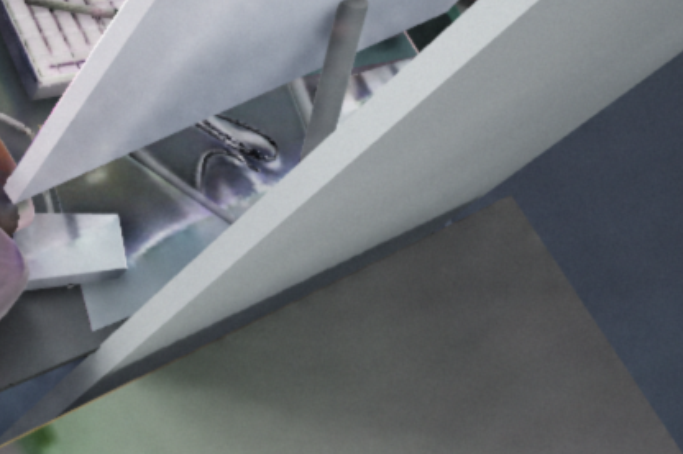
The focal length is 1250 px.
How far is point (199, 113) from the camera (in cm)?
102.0
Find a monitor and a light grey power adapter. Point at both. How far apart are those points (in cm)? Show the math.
Monitor: at (217, 22), depth ≈ 84.2 cm
Light grey power adapter: at (69, 246), depth ≈ 96.8 cm
Offset across the image ≈ 19.7 cm
Depth offset = 96.8 - 84.2 = 12.6 cm
Straight-line distance = √(offset across the image² + depth offset²) = √(19.7² + 12.6²) = 23.4 cm
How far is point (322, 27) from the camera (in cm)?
102.1
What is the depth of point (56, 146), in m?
0.86
